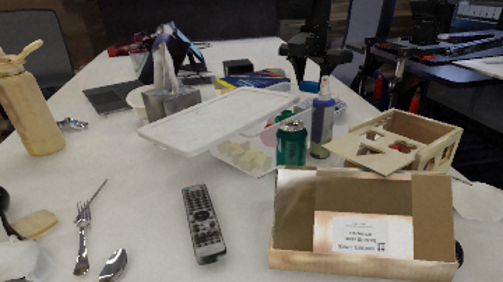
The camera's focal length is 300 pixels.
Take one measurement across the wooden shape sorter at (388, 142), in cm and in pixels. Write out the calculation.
True size ≈ 19.5 cm
Edges: (348, 131), (452, 160)
Size in the image = √((452 − 348)² + (160 − 131)²) = 108 px
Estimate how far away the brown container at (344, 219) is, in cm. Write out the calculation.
True size ≈ 25.0 cm
Edges: (272, 213), (453, 229)
Size in the image = √((453 − 272)² + (229 − 213)²) = 182 px
Depth = focal length × true size / size in the image = 300 × 25.0 / 182 = 41.2 cm
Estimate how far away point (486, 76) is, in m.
0.746
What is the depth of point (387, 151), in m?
0.486
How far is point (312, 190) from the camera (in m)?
0.451
